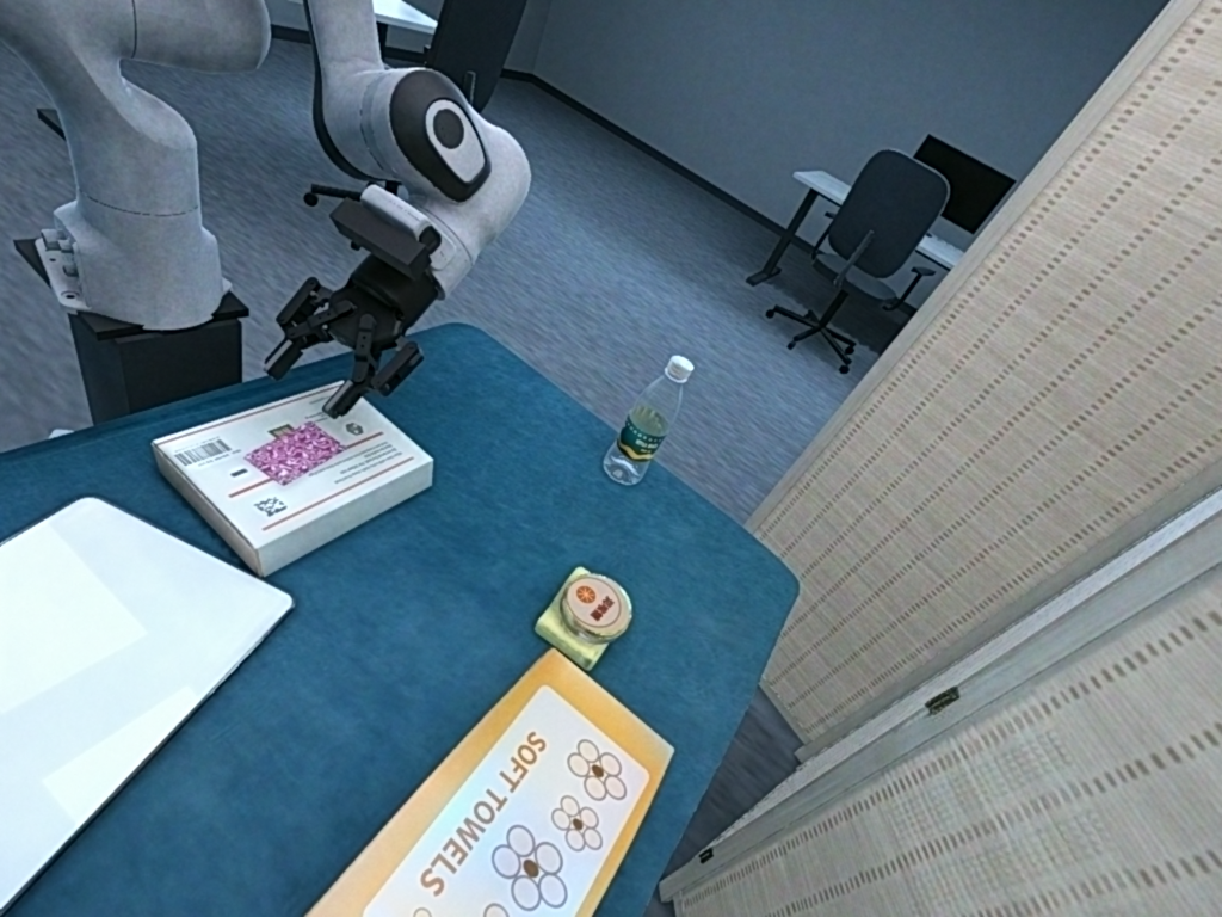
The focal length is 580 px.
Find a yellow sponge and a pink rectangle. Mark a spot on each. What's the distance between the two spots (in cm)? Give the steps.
Yellow sponge: at (560, 640), depth ~ 59.8 cm
Pink rectangle: at (276, 456), depth ~ 59.5 cm
Difference in the image plane ~ 34.8 cm
Depth difference = 59.8 - 59.5 = 0.3 cm
Total distance = sqrt(difference in the image plane**2 + depth difference**2) = sqrt(34.8**2 + 0.3**2) = 34.8 cm
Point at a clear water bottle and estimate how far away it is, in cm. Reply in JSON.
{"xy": [654, 412], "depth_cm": 75.6}
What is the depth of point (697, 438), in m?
2.373
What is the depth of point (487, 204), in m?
0.596
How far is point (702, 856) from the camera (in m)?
1.036
